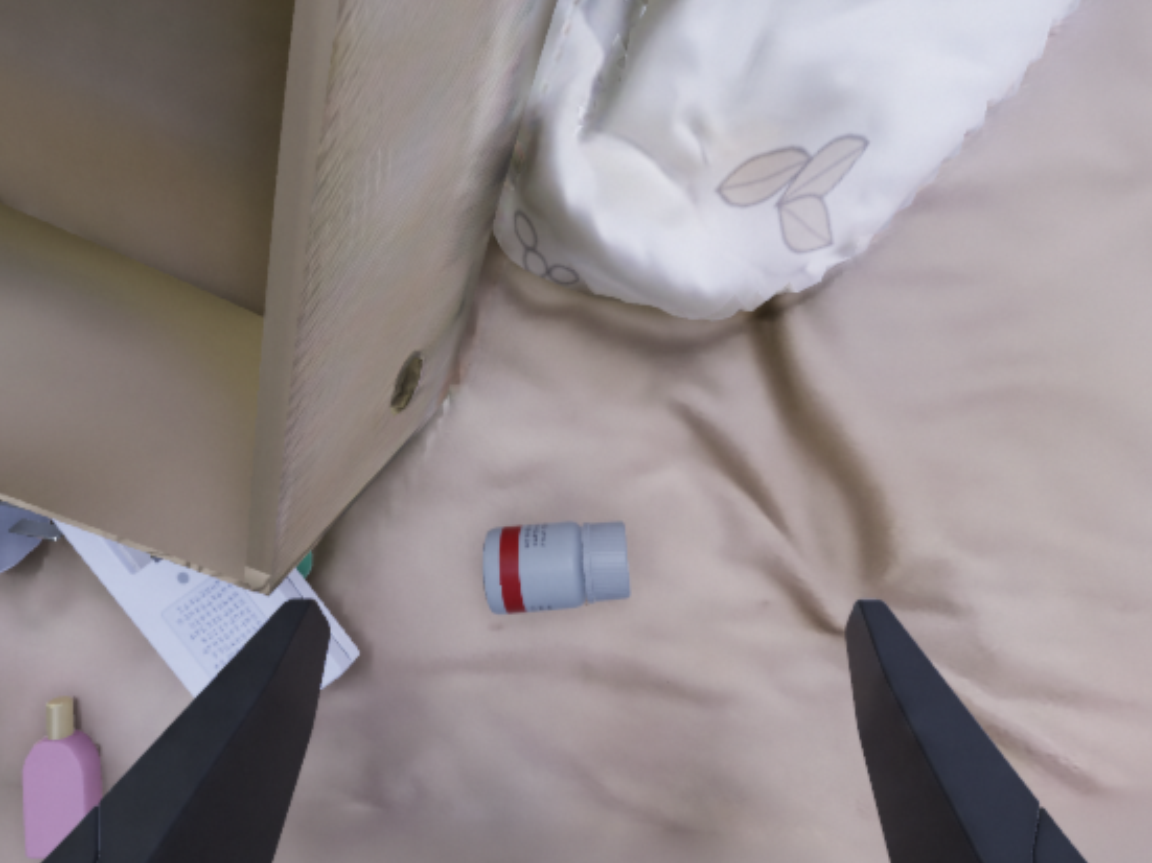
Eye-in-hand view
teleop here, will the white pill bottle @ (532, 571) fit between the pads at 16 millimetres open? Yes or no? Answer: no
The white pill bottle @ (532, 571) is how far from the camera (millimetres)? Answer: 227
